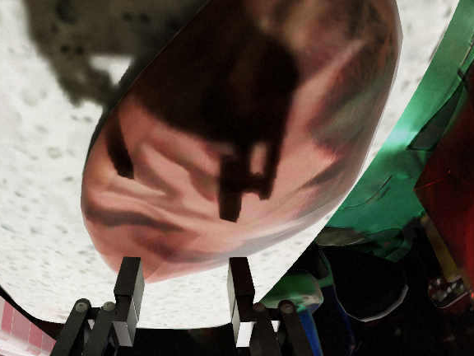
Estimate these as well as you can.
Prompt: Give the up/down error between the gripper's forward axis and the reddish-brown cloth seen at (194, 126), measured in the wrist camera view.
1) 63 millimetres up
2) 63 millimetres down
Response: 1) 63 millimetres up

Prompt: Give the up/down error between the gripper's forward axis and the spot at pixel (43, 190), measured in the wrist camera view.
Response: 3 millimetres up

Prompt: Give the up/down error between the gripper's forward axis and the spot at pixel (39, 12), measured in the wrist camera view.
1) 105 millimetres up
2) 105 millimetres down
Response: 1) 105 millimetres up

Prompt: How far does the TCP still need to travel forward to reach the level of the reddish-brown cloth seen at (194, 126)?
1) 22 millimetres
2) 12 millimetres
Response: 2) 12 millimetres

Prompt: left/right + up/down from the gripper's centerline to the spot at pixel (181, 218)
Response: 3 millimetres left; 1 millimetre up

